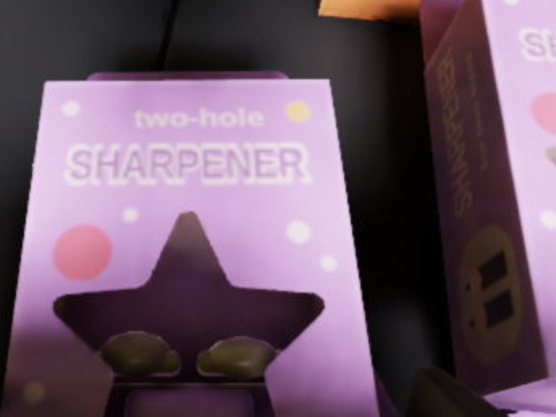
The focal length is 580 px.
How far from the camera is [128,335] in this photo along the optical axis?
8.5 cm

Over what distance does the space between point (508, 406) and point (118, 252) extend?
0.077 metres

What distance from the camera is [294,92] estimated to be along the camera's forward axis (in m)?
0.102

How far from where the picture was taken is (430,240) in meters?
0.165

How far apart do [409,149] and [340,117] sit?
22mm

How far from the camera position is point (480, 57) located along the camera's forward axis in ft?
0.379

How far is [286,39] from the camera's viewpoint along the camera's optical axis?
18.7 centimetres

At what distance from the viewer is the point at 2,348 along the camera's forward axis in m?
0.137

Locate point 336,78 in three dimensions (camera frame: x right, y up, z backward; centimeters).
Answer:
(1.7, 4.1, -18.3)

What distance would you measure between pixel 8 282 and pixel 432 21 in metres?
0.128

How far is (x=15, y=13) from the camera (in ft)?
0.583

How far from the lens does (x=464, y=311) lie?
0.116 metres

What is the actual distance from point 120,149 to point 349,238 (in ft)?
0.128

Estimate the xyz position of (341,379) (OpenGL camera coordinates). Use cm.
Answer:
(0.8, -2.3, -8.4)

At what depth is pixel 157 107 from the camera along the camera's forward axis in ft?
0.319

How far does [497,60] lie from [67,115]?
7.7 centimetres

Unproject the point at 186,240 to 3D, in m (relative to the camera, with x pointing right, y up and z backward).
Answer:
(-0.019, -0.006, -0.121)
